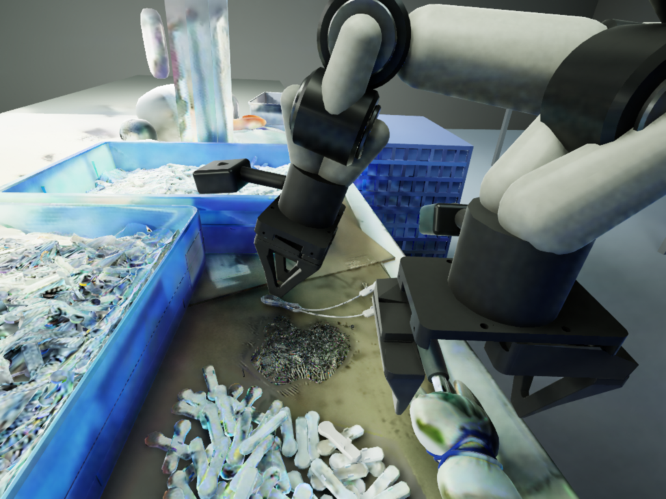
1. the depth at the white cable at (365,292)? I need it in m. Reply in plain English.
The distance between the camera and the white cable at (365,292) comes out to 0.438 m.
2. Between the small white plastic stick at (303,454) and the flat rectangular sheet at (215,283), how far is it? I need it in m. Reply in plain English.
The straight-line distance between the flat rectangular sheet at (215,283) and the small white plastic stick at (303,454) is 0.241 m.
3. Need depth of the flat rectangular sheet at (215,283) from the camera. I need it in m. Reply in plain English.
The picture puts the flat rectangular sheet at (215,283) at a depth of 0.438 m.
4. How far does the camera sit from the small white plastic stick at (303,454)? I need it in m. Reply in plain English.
Seen from the camera, the small white plastic stick at (303,454) lies at a depth of 0.260 m.
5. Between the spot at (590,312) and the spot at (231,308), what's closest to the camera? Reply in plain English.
Of the spot at (590,312) and the spot at (231,308), the shallower in depth is the spot at (590,312).
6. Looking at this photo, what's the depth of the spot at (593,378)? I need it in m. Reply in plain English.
From the lens, the spot at (593,378) is about 0.184 m away.
